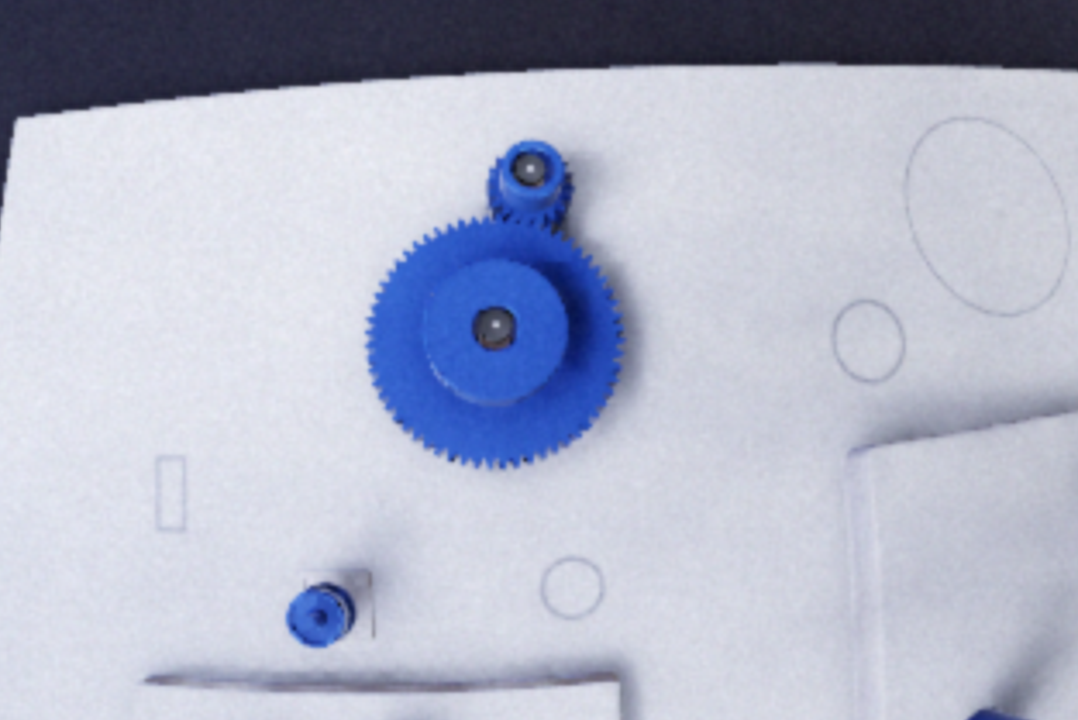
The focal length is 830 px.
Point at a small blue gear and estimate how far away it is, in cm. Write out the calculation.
Position in the image: (552, 201)
Edge pixels: (489, 176), (574, 188)
Apparent size = sqrt((574 - 489)**2 + (188 - 176)**2) = 86 px
True size ~ 2.2 cm
Distance = focal length * true size / apparent size = 830 * 2.2 / 86 = 21.2 cm
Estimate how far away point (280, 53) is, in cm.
24.2
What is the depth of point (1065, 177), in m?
0.206
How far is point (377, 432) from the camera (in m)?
0.199
